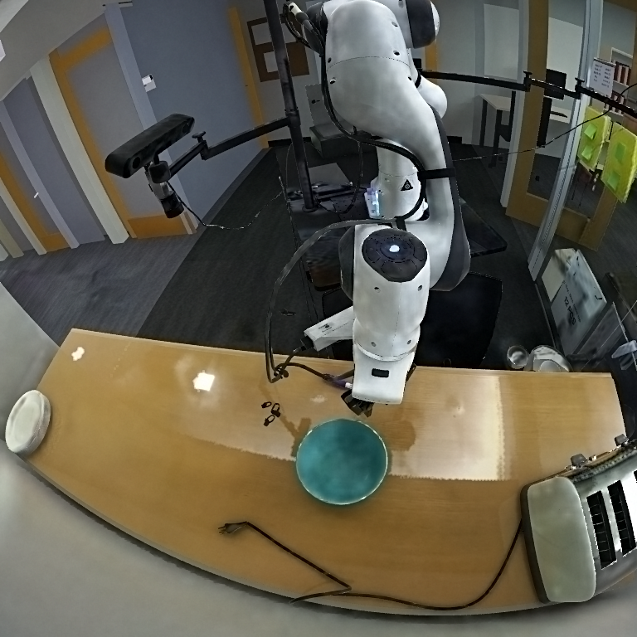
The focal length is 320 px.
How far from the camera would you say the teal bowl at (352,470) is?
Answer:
Around 59.7 cm.
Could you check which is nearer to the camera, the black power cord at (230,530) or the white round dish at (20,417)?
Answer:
The black power cord is closest.
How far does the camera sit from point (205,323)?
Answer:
It's 205.7 cm away.
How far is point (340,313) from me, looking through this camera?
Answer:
About 50.6 cm.
